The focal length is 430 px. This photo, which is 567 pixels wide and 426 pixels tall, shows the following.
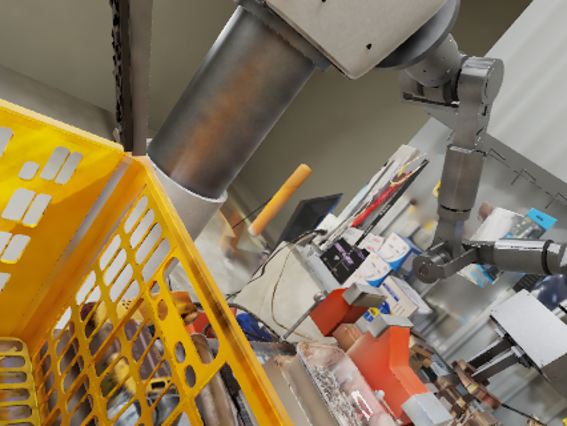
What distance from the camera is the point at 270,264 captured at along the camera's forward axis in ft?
4.90

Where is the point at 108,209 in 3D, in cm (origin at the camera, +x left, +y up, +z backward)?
(15.3, 0.3, -36.4)

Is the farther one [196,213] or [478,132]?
[478,132]

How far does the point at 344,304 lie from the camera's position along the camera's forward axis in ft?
2.10

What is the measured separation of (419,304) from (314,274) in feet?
1.13

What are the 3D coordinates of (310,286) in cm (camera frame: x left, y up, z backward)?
(-7.9, -23.1, -136.5)

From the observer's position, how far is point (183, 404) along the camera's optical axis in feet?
0.86

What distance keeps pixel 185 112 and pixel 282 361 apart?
0.36 meters

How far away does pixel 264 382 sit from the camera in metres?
0.23

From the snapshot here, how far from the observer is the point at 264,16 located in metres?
0.53

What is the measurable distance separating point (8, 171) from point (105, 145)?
71 mm

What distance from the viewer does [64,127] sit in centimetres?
31.0

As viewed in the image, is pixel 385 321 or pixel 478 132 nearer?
pixel 385 321

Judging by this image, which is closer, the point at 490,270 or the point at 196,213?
the point at 196,213

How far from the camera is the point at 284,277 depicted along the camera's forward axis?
1441 millimetres

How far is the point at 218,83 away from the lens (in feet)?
1.86

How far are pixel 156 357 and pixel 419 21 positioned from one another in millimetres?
546
